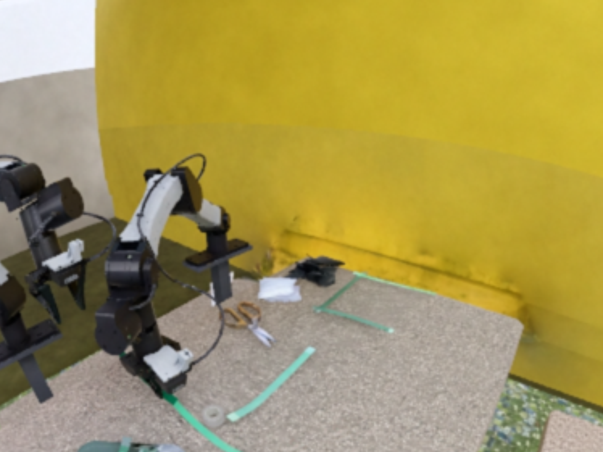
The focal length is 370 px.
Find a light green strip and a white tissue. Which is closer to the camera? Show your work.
Light green strip: pixel (310, 351), depth ≈ 80.2 cm
White tissue: pixel (281, 291), depth ≈ 102.4 cm
Depths: 80.2 < 102.4
Closer to the camera: light green strip
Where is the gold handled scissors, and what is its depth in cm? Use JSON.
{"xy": [242, 325], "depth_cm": 88.1}
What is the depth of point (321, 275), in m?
1.089
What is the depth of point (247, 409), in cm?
64.7
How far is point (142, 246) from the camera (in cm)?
53.0
